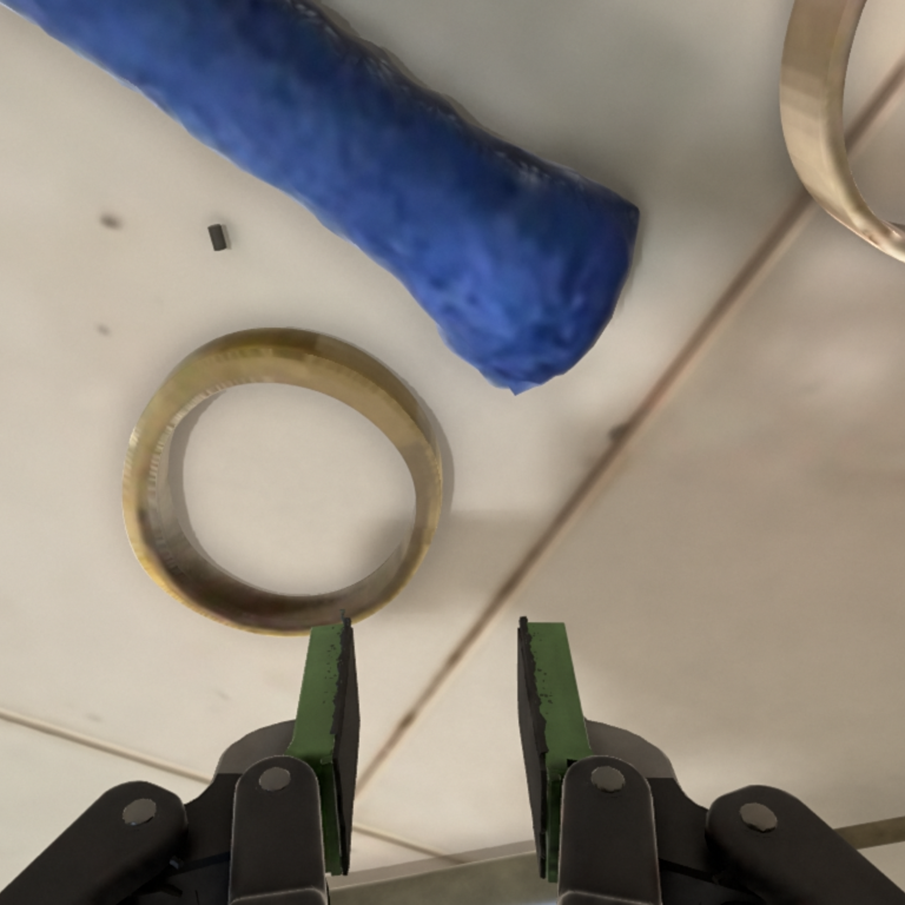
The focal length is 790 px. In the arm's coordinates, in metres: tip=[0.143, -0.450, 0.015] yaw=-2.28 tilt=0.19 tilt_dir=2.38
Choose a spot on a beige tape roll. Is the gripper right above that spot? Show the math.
Beige tape roll: at (824, 85)
Spot straight below the gripper: (437, 509)
Gap right in the image ~ 0.068 m
Gap up in the image ~ 0.096 m
Image right, in the arm's axes = (cos(yaw), sin(yaw)) = (cos(-2.28), sin(-2.28)) = (-0.651, -0.759)
Image up, in the arm's axes = (-sin(yaw), cos(yaw)) = (0.759, -0.651)
Move = gap right * image right + gap up * image up = 0.068 * (-0.651, -0.759) + 0.096 * (0.759, -0.651) = (0.029, -0.114) m
Goal = tip + move = (0.143, -0.450) + (0.029, -0.114) = (0.172, -0.564) m
Length of the move = sqrt(0.029**2 + (-0.114)**2) = 0.118 m
Lined up (within 0.02 m)? 0.118 >= 0.02, so no
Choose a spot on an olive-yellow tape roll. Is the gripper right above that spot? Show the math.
Olive-yellow tape roll: at (170, 552)
Spot straight below the gripper: (437, 509)
Gap right in the image ~ -0.073 m
Gap up in the image ~ -0.014 m
Image right, in the arm's axes = (cos(yaw), sin(yaw)) = (cos(-2.28), sin(-2.28)) = (-0.651, -0.759)
Image up, in the arm's axes = (-sin(yaw), cos(yaw)) = (0.759, -0.651)
Move = gap right * image right + gap up * image up = -0.073 * (-0.651, -0.759) + (-0.014) * (0.759, -0.651) = (0.037, 0.065) m
Goal = tip + move = (0.143, -0.450) + (0.037, 0.065) = (0.180, -0.385) m
Length of the move = sqrt(0.037**2 + 0.065**2) = 0.075 m
Lined up (within 0.02 m)? 0.075 >= 0.02, so no
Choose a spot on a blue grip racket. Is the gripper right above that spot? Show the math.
Blue grip racket: at (296, 111)
Spot straight below the gripper: (437, 509)
Gap right in the image ~ -0.022 m
Gap up in the image ~ 0.098 m
Image right, in the arm's axes = (cos(yaw), sin(yaw)) = (cos(-2.28), sin(-2.28)) = (-0.651, -0.759)
Image up, in the arm's axes = (-sin(yaw), cos(yaw)) = (0.759, -0.651)
Move = gap right * image right + gap up * image up = -0.022 * (-0.651, -0.759) + 0.098 * (0.759, -0.651) = (0.089, -0.047) m
Goal = tip + move = (0.143, -0.450) + (0.089, -0.047) = (0.232, -0.497) m
Length of the move = sqrt(0.089**2 + (-0.047)**2) = 0.101 m
Lined up (within 0.02 m)? 0.101 >= 0.02, so no
